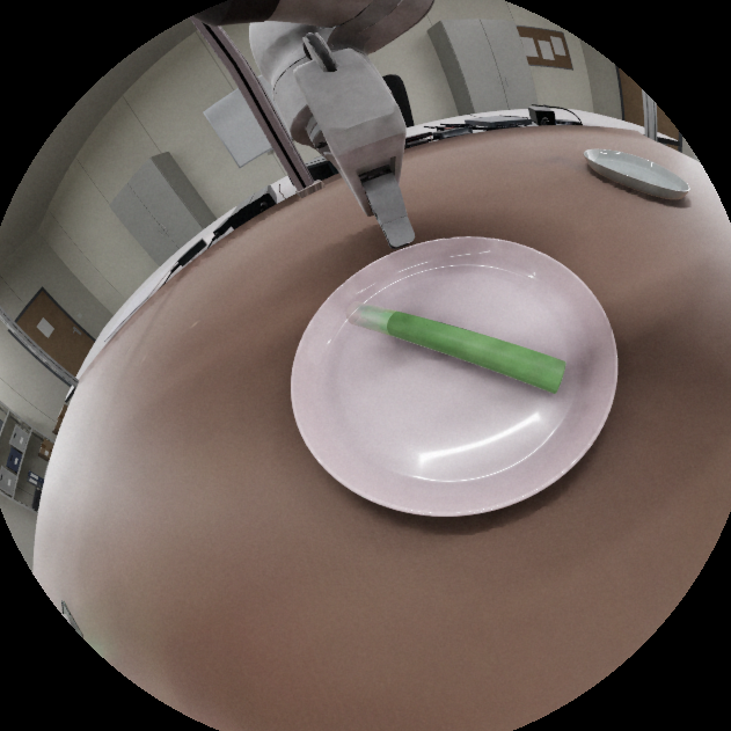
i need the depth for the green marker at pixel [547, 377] 103 millimeters
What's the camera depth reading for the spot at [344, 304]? 196 millimeters
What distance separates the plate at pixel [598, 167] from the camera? 197 millimeters
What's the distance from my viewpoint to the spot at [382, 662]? 68 millimeters
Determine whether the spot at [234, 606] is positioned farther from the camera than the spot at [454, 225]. no
